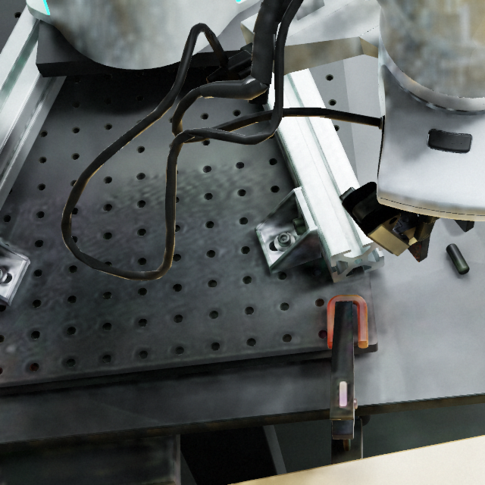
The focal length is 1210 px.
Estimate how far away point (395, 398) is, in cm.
84.2
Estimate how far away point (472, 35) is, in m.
0.53
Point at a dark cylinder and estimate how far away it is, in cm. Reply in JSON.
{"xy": [456, 254], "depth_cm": 88.9}
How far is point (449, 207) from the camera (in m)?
0.58
